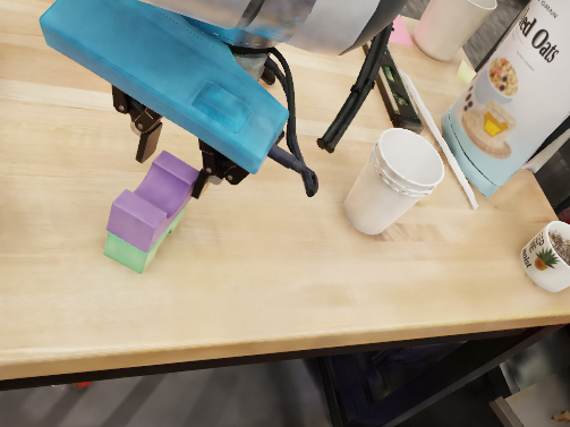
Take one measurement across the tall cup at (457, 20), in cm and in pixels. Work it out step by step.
Real size ≈ 8.9 cm
Edges: (429, 2), (474, 32)
Apparent size = √((474 - 429)² + (32 - 2)²) = 54 px
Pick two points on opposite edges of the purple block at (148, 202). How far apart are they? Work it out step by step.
Real size ≈ 8.3 cm
Edges: (120, 238), (183, 161)
Apparent size = √((183 - 120)² + (238 - 161)²) = 99 px
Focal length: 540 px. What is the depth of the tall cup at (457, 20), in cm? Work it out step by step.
Depth = focal length × real size / apparent size = 540 × 8.9 / 54 = 89.0 cm
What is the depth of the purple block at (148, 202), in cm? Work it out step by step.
Depth = focal length × real size / apparent size = 540 × 8.3 / 99 = 45.3 cm
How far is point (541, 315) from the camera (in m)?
0.680
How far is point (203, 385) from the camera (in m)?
1.486
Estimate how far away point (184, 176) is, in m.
0.458
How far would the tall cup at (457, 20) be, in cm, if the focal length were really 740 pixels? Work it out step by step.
Depth = focal length × real size / apparent size = 740 × 8.9 / 54 = 122.0 cm
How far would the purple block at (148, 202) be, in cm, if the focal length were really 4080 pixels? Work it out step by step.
Depth = focal length × real size / apparent size = 4080 × 8.3 / 99 = 342.1 cm
